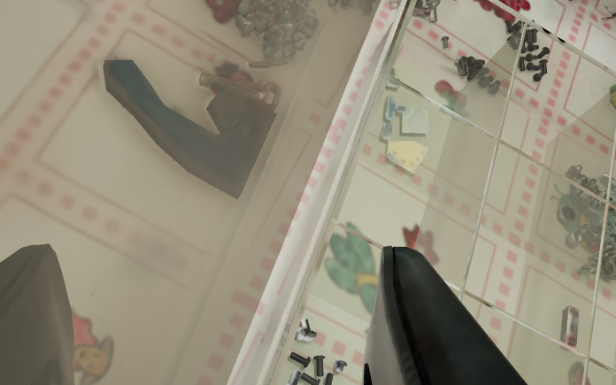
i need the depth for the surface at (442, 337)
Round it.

6 centimetres.

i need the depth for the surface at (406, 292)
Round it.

7 centimetres.

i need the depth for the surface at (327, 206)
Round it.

22 centimetres.

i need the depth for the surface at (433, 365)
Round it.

6 centimetres.

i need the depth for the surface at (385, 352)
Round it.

7 centimetres.

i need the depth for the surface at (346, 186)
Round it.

22 centimetres.

